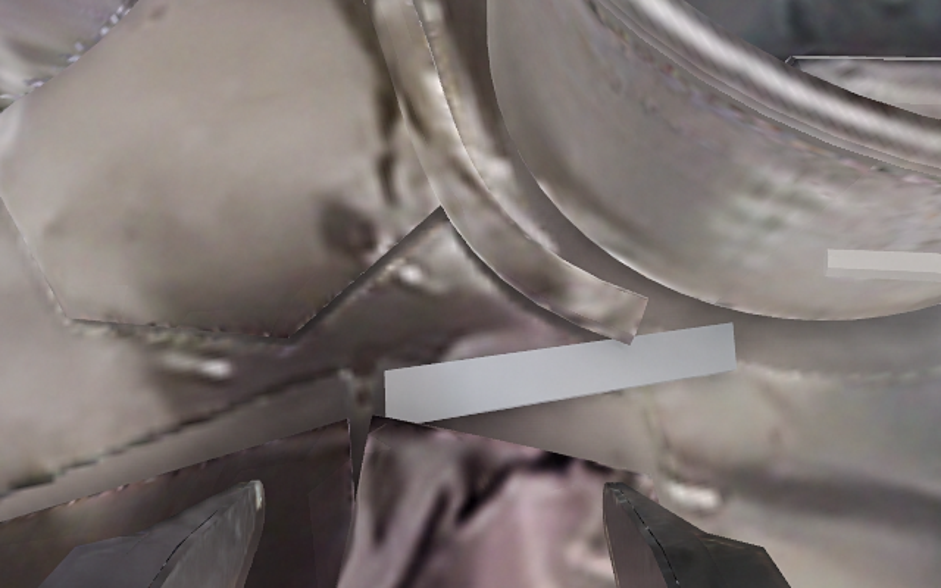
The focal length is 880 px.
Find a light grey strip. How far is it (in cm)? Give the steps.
Pixel: (615, 369)
Endpoints: (385, 399), (735, 349)
Span in the image = √((735 − 385)² + (399 − 349)²) = 354 px
True span ≈ 8.0 cm
Distance from the camera = focal length × true span / span in the image = 880 × 8.0 / 354 = 19.9 cm
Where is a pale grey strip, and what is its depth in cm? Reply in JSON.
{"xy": [885, 269], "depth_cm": 9.8}
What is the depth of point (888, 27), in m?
0.168
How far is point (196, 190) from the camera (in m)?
0.197
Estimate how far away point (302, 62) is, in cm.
20.8
